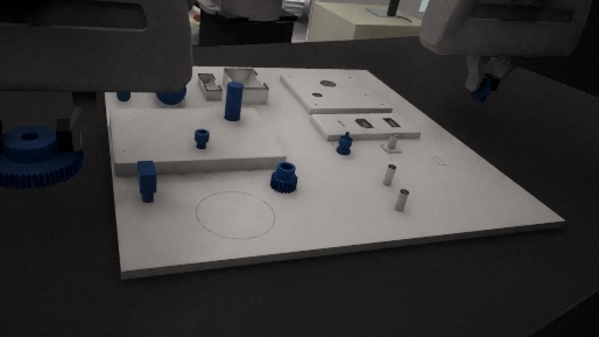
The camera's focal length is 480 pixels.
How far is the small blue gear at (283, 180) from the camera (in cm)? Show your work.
Physical size ≈ 2.8 cm
Endpoints: (281, 193), (287, 162)
Size in pixels = sqrt((287 - 281)^2 + (193 - 162)^2) = 32 px
Distance = focal length * physical size / size in pixels = 480 * 2.8 / 32 = 42.0 cm
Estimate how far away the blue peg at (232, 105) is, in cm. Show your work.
Physical size ≈ 3.9 cm
Endpoints: (231, 121), (235, 81)
Size in pixels = sqrt((235 - 231)^2 + (121 - 81)^2) = 40 px
Distance = focal length * physical size / size in pixels = 480 * 3.9 / 40 = 46.8 cm
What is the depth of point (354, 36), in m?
1.956
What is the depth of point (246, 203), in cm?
38.7
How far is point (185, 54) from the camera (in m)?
0.293
